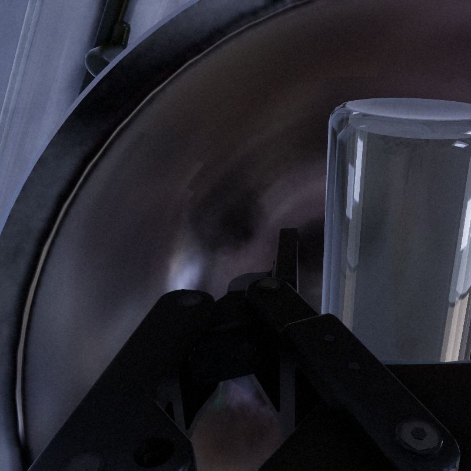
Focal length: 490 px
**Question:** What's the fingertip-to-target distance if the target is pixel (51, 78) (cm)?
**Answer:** 13.8 centimeters

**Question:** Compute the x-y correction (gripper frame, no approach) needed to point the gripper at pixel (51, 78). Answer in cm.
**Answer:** left 12.1 centimeters, up 5.3 centimeters

